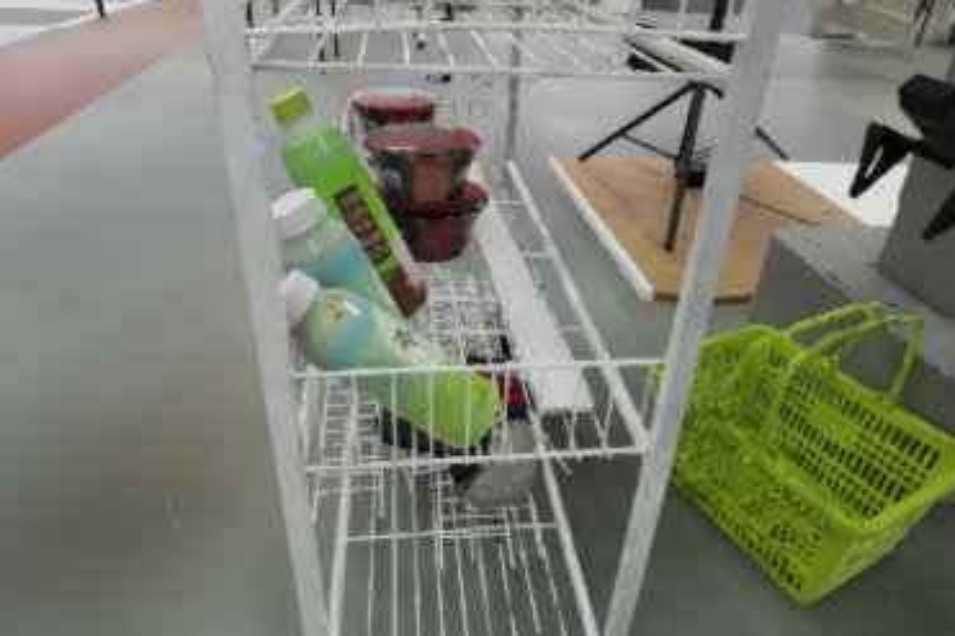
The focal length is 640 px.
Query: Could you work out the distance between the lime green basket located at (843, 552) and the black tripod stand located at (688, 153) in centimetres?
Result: 124 cm
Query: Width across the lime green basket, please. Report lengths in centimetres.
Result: 36 cm
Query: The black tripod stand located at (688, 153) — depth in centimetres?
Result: 174 cm
